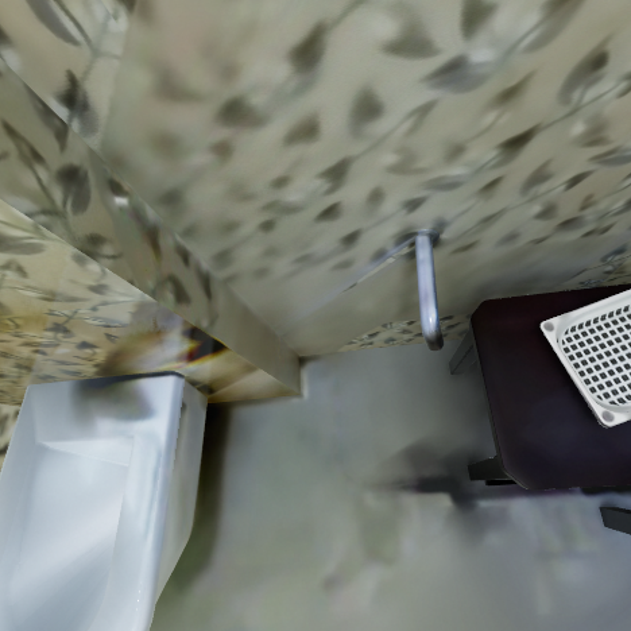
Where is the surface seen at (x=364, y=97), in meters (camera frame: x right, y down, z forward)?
(0.054, -0.226, 0.354)

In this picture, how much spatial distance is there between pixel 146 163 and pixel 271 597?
1.071 metres

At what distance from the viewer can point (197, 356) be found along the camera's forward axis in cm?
75.2

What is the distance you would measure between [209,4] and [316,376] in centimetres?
100.2

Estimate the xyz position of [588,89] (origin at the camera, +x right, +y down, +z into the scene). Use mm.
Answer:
(288, -239, 338)

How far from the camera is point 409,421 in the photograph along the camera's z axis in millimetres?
1062

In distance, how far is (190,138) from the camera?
405 millimetres

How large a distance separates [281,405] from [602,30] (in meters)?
1.094

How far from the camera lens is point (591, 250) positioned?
62.8 cm

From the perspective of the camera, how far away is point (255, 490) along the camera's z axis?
1103 mm

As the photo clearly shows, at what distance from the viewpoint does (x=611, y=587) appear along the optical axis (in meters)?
0.823

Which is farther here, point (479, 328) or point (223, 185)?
point (479, 328)

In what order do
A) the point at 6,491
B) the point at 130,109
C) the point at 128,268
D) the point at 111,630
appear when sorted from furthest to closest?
the point at 6,491 → the point at 111,630 → the point at 128,268 → the point at 130,109

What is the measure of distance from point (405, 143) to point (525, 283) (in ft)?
1.702

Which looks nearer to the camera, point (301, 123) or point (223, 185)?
point (301, 123)

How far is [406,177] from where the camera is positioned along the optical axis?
0.457 meters

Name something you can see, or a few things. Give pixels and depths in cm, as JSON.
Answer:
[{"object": "bent metal pipe", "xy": [429, 293], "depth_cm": 54.0}]

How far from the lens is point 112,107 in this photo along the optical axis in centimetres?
37.1
